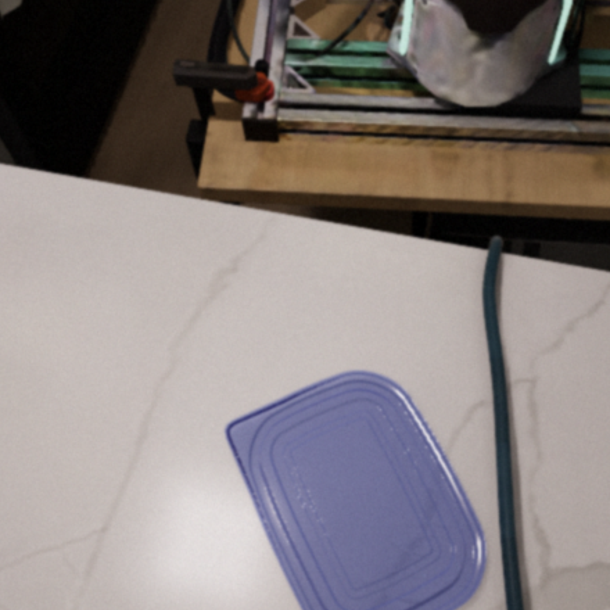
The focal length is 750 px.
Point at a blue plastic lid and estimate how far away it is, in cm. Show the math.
Location: (333, 497)
Edges: (273, 550), (451, 465)
Size in the image = sqrt((451 - 273)**2 + (550 - 465)**2) = 197 px
True size ~ 12.2 cm
Depth = focal length * true size / size in the image = 750 * 12.2 / 197 = 46.4 cm
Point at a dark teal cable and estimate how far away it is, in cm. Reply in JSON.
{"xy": [488, 305], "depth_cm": 48.9}
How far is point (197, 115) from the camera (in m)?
1.795
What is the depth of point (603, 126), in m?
0.779
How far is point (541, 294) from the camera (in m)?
0.528
